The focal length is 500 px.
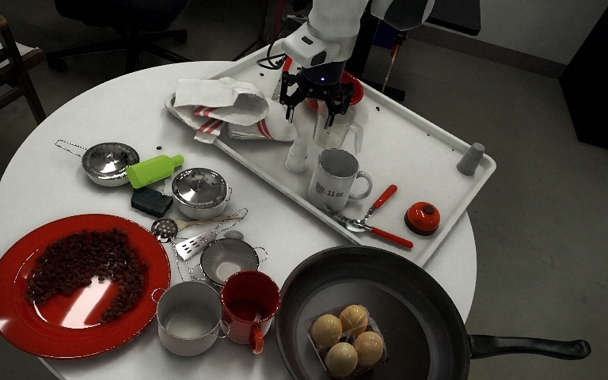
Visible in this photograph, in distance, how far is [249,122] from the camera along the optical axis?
1047 mm

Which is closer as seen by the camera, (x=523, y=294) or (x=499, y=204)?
(x=523, y=294)

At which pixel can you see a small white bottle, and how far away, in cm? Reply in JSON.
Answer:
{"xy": [299, 158], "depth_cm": 102.2}

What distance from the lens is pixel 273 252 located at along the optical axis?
907 mm

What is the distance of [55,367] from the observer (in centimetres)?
70.1

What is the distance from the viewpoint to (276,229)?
0.94 meters

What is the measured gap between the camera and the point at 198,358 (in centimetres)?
75.0

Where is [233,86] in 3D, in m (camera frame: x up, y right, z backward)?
(0.230, -0.156, -1.116)

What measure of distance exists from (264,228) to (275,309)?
0.735 feet

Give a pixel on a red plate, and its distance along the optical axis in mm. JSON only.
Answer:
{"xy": [45, 326], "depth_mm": 733}

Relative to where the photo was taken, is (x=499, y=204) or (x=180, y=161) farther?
(x=499, y=204)

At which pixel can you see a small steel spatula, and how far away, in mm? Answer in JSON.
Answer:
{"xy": [205, 237], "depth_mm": 889}

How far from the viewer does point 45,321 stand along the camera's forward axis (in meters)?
0.74

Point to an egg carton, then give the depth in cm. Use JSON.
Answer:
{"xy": [339, 338], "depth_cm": 73.4}

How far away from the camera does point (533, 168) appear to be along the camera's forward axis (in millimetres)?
2437

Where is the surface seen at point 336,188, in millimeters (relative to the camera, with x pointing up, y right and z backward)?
(2, 62, -947)

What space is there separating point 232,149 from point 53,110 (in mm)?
1357

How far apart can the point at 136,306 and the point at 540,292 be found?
1.64 meters

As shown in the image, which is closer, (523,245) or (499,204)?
(523,245)

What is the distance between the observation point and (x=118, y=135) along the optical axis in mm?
1028

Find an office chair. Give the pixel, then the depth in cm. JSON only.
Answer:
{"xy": [129, 17], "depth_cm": 186.6}

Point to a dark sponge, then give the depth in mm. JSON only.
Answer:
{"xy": [150, 200], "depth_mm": 911}

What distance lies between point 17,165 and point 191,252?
37.4 cm
